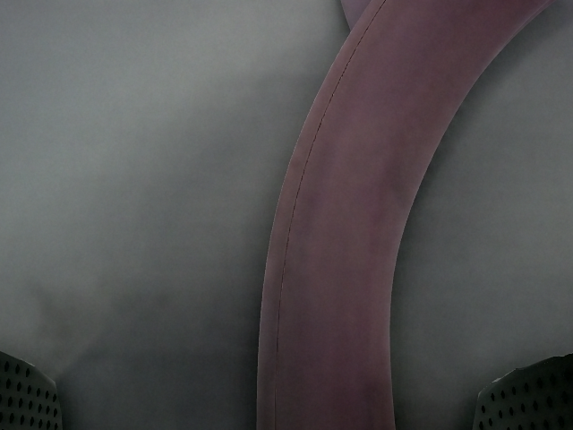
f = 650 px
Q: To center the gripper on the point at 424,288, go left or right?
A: Right
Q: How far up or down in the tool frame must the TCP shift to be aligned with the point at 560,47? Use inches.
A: 1.3 in up
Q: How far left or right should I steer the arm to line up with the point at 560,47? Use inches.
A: 2.0 in to the right
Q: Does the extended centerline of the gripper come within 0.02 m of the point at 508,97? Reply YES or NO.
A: NO
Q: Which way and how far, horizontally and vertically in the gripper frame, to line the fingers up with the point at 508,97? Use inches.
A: 1.6 in to the right and 1.0 in up
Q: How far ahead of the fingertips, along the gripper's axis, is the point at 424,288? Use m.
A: Around 0.018 m
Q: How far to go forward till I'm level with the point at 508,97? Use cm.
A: Around 4.0 cm
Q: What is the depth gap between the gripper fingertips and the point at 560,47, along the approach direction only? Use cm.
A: Around 4.6 cm
